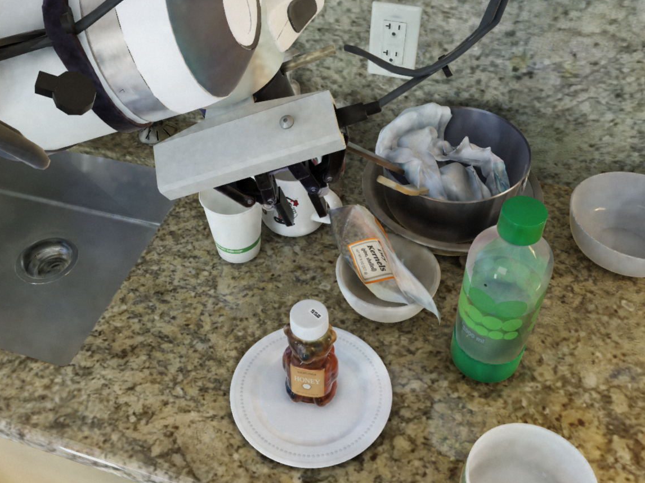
### Which sits in front relative to the camera, the white cloth located at 425,161 or the honey bottle located at 301,362?
The honey bottle.

### In this image, which is closer: the snack bag located at 357,242 or the green soda bottle located at 500,343?
The green soda bottle.

### How broad is the green soda bottle located at 500,343?
8.2 centimeters.

### distance the honey bottle located at 301,362 and the snack bag located at 357,242
18.7 centimeters.

